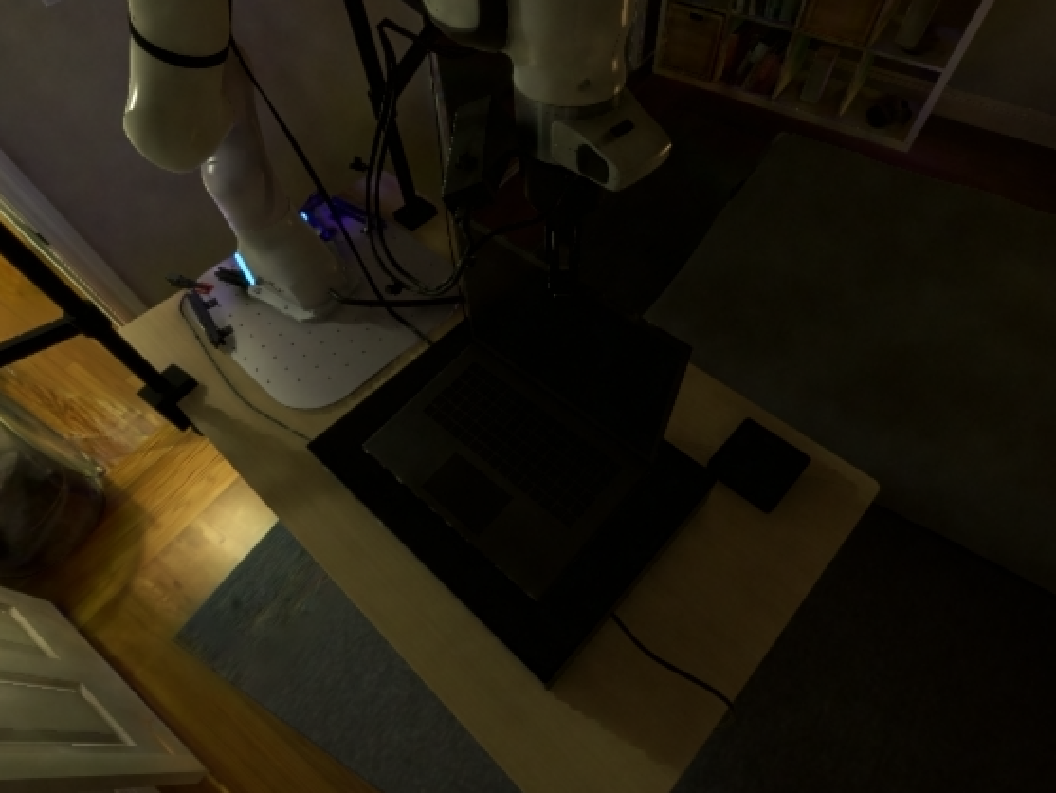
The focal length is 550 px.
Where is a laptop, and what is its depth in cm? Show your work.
Position in the image: (537, 460)
Opposite edges: (440, 371), (636, 487)
Apparent span = √((636 − 440)² + (487 − 371)²) = 228 px
True span ≈ 33.9 cm
Distance = focal length × true span / apparent span = 550 × 33.9 / 228 = 81.8 cm
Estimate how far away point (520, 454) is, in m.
0.755
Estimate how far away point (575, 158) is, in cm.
43.0
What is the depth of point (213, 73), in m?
0.741
